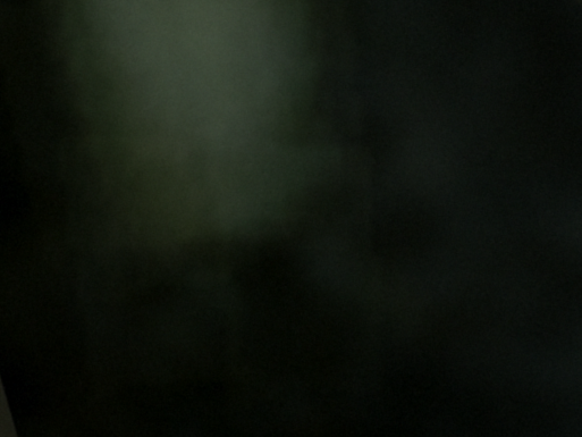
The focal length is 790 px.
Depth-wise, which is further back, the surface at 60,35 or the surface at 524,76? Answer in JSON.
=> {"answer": "surface at 60,35"}
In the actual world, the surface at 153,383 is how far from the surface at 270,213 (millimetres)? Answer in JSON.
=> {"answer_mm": 381}
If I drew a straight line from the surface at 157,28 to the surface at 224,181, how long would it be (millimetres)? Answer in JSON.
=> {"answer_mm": 232}
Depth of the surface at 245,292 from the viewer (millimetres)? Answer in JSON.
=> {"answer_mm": 1189}
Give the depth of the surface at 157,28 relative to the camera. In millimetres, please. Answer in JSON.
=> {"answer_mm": 1098}
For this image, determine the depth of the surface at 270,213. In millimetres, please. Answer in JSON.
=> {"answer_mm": 1133}
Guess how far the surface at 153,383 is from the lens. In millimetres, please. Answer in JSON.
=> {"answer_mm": 1302}
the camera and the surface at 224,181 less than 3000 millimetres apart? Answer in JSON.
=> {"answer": true}
